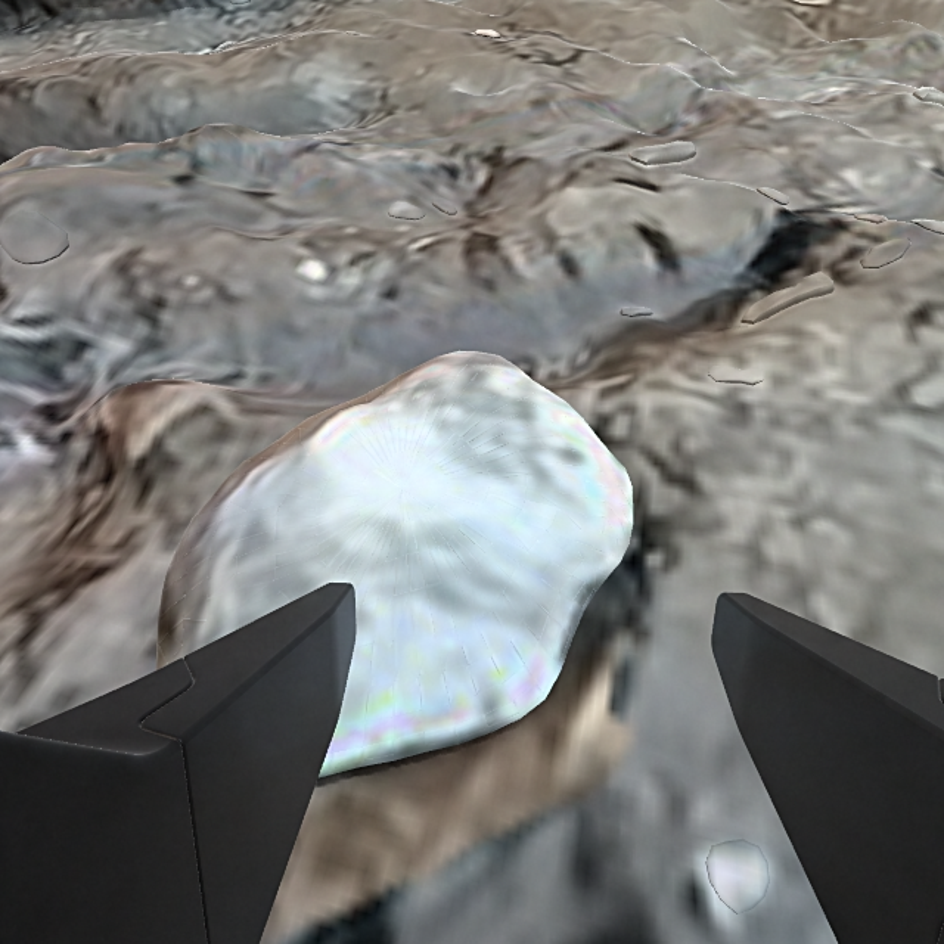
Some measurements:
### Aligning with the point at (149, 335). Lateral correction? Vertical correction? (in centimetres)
left 14.3 cm, up 3.1 cm

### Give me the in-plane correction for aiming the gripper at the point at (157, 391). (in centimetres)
left 11.6 cm, up 1.8 cm

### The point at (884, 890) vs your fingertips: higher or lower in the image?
lower

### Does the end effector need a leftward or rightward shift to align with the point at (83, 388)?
left

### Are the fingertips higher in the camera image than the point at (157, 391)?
no

